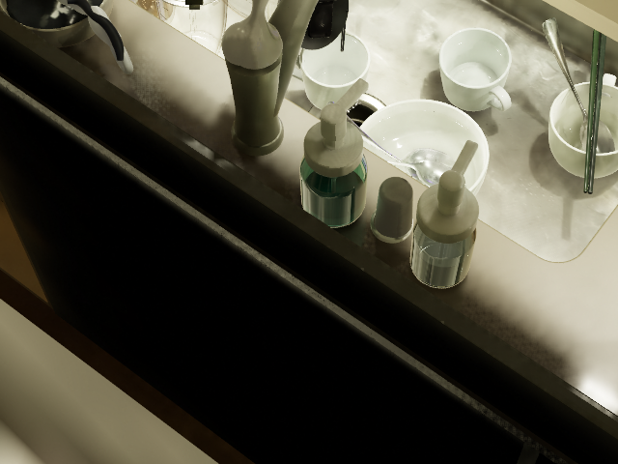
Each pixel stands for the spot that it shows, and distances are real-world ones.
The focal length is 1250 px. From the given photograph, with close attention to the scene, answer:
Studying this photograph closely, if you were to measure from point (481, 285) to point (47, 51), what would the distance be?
50.8 centimetres

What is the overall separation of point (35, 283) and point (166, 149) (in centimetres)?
99.8

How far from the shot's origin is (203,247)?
1.43m

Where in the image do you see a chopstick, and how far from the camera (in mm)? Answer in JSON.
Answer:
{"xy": [597, 117], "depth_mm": 1491}

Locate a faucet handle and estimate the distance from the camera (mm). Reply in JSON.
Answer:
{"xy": [257, 45], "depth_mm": 1215}

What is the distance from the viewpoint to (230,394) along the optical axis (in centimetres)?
181.7

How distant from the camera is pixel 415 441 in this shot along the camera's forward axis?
1.44 metres

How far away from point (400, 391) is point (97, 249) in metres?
0.55

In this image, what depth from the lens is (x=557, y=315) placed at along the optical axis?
1254 millimetres

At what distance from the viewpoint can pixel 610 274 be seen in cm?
127.6

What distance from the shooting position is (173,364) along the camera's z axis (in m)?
1.90

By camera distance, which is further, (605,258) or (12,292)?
(12,292)

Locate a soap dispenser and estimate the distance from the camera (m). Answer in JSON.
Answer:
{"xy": [452, 260], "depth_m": 1.212}

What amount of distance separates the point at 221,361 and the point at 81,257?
0.26 metres

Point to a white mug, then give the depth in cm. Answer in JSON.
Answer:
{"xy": [469, 65], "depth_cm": 158.2}

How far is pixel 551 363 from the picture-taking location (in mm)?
1228

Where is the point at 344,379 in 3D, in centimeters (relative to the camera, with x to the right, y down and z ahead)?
(4.1, 17.0, 144.3)

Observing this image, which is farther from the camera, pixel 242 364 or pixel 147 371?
pixel 147 371

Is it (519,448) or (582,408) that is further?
(519,448)

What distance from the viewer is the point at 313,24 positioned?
5.021 feet

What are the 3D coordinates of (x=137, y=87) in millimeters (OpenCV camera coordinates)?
(-191, -161, 1403)
